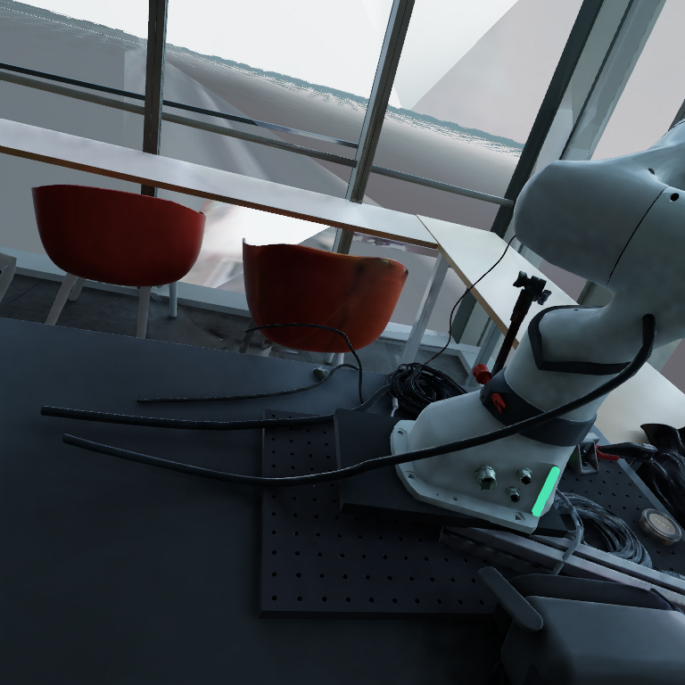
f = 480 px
**Question:** The chair seen at column 115, row 243 is how far from the grey cable coil seen at column 572, row 507? [mm]
**Answer:** 1563 mm

**Question:** Need to know the nearer one: the point at column 34, row 376 or the point at column 136, row 464.
**Answer:** Should be the point at column 136, row 464.

**Question:** Let me check the distance from the point at column 136, row 464 to the black cable coil seen at column 399, row 383. [mm]
**Answer:** Just about 461 mm.

**Question:** Find the depth of the point at column 481, row 640. [mm]
**Answer:** The camera is 498 mm from the point at column 481, row 640.

**Question:** Between the grey cable coil seen at column 572, row 507 and the chair seen at column 115, row 243, what's closest to the camera?
**Answer:** Should be the grey cable coil.

